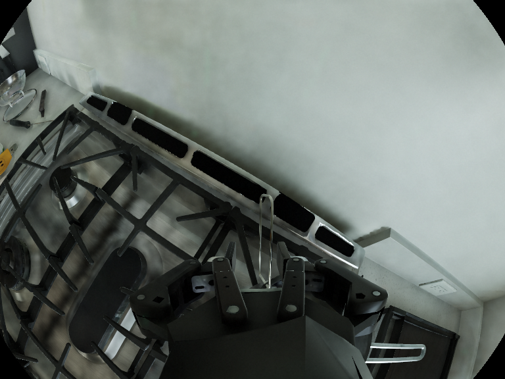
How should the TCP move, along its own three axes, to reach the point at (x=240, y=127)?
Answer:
22 mm left; 138 mm up; 143 mm forward
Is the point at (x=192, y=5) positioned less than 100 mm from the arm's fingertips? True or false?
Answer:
false
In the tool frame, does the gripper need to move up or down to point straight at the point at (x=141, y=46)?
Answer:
up
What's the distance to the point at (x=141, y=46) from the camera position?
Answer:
242 mm
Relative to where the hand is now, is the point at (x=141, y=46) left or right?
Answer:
left
